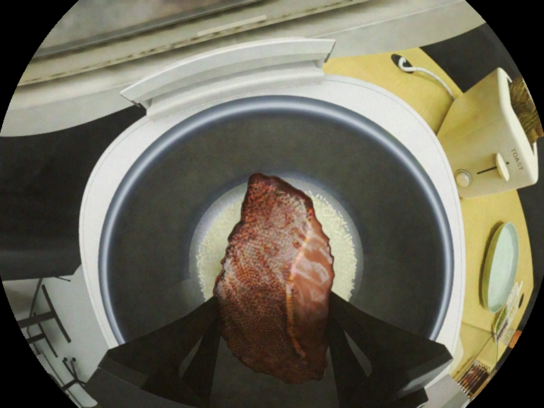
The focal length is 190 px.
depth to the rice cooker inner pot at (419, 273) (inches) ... 4
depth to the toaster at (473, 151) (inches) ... 6
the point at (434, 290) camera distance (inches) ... 3
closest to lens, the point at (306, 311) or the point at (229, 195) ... point at (306, 311)
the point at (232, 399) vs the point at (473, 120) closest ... point at (232, 399)
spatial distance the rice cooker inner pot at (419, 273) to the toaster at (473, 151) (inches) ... 9
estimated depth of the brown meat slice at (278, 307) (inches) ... 4
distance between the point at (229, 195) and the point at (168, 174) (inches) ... 3
